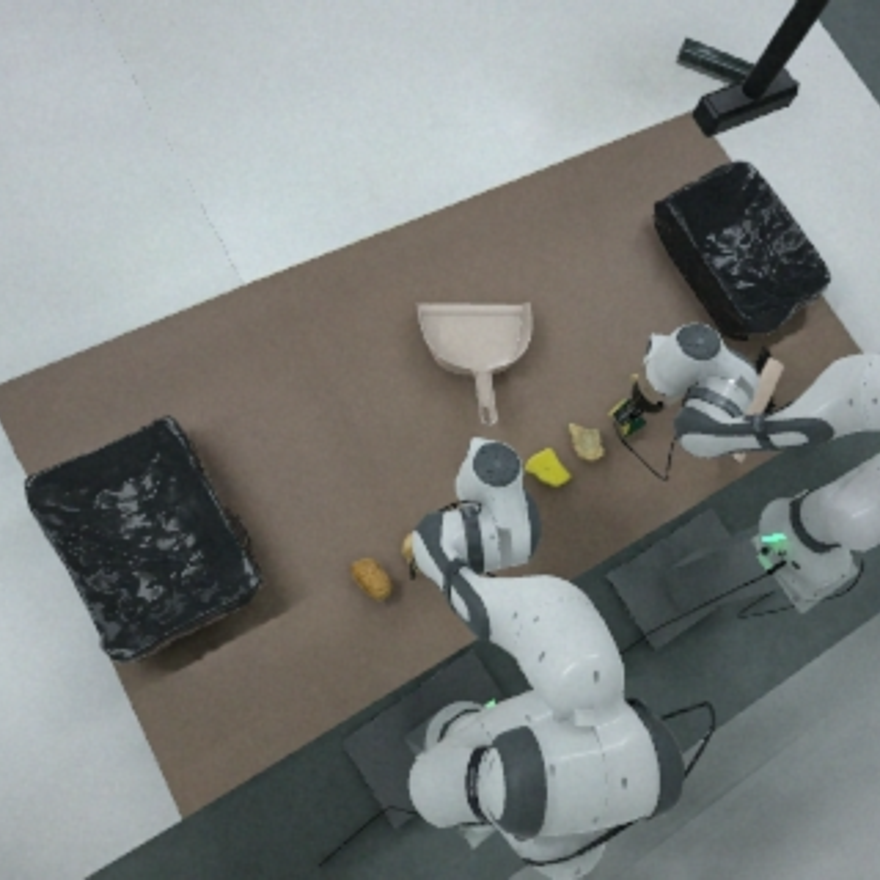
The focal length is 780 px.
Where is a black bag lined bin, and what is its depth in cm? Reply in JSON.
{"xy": [108, 512], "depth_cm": 125.2}
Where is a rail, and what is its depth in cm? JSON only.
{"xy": [705, 56], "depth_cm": 185.6}
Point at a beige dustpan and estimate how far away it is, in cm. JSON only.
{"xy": [493, 331], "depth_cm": 157.4}
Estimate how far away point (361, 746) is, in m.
1.968
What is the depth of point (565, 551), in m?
1.474
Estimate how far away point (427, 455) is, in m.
1.472
